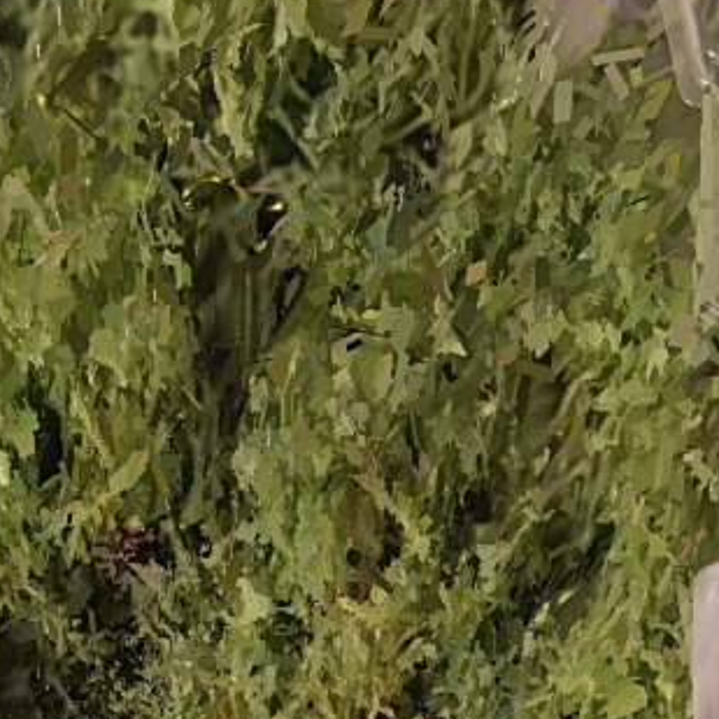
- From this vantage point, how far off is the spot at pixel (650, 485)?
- ~1.58m
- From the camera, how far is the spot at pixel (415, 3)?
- ~1.67m
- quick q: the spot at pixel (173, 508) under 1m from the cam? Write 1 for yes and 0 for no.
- 0
